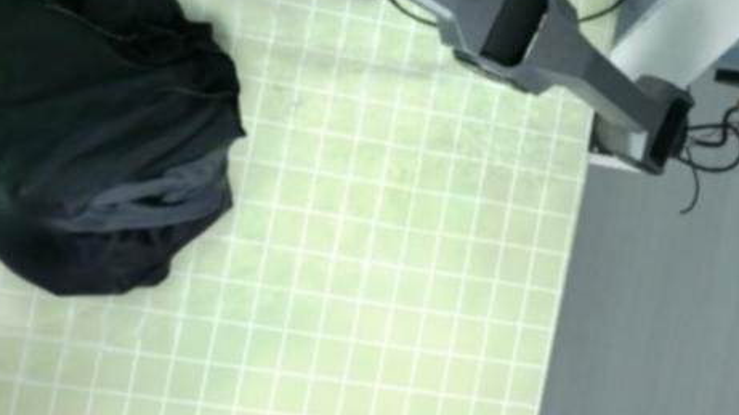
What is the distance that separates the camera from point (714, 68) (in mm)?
1879

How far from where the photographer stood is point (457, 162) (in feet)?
3.91

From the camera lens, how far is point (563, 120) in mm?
1189

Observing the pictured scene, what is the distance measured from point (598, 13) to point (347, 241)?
403 millimetres

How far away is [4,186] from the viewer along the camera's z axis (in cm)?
105.5

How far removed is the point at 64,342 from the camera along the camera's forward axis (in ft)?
3.94

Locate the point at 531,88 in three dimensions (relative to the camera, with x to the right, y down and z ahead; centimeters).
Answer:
(14.5, -10.6, 88.0)

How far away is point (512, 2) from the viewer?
84.8 centimetres

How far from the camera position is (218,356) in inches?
47.57

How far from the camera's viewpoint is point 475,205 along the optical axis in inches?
47.15

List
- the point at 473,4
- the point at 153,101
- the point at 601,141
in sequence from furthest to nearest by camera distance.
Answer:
the point at 601,141, the point at 153,101, the point at 473,4

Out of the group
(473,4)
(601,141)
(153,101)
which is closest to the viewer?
(473,4)

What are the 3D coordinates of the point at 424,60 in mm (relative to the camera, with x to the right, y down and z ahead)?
(65, -175, 1177)

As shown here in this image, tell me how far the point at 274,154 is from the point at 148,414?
0.32 m

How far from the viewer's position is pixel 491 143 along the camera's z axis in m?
1.19

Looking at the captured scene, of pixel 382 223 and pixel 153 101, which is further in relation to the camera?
pixel 382 223

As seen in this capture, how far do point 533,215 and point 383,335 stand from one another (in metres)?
0.23

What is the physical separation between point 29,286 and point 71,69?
0.28 metres

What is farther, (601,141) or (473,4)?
(601,141)

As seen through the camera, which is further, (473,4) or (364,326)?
(364,326)

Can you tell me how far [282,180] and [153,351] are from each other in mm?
239

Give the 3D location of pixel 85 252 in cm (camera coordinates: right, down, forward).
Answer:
(-28.7, 4.3, 110.4)

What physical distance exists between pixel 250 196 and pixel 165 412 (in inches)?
10.29
